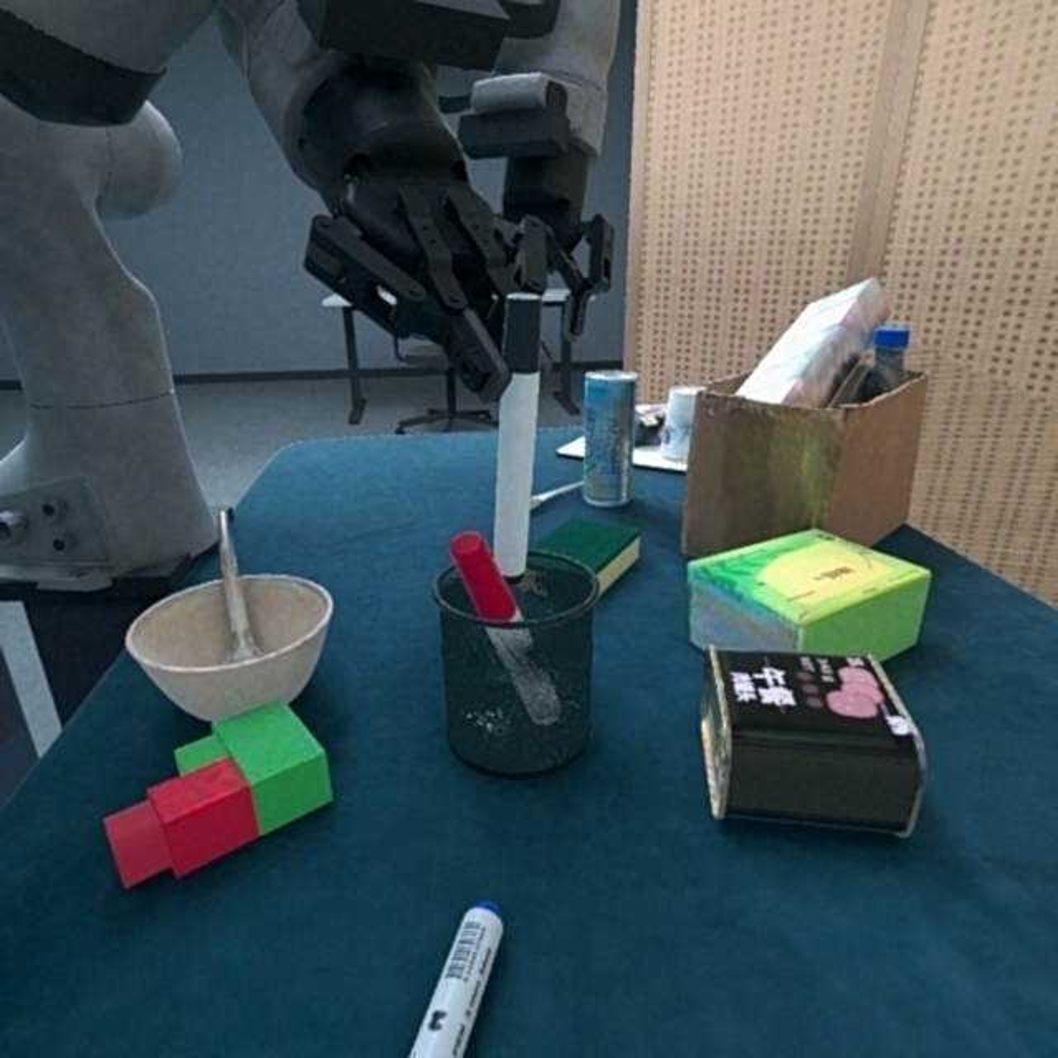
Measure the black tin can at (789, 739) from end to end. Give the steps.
Real size ≈ 11.3 cm
Edges: (702, 734), (923, 747)
Apparent size = sqrt((923 - 702)^2 + (747 - 734)^2) = 221 px
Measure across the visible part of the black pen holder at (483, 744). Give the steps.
Real size ≈ 8.0 cm
Edges: (443, 674), (591, 659)
Apparent size = sqrt((591 - 443)^2 + (674 - 659)^2) = 149 px
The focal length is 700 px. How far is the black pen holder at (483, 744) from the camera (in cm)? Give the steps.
Distance from the camera = focal length * real size / apparent size = 700 * 8.0 / 149 = 37.6 cm
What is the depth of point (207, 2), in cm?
33.8
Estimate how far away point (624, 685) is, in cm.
45.4
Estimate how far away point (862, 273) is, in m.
1.349
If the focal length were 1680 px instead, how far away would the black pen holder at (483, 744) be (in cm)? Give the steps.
Distance from the camera = focal length * real size / apparent size = 1680 * 8.0 / 149 = 90.2 cm
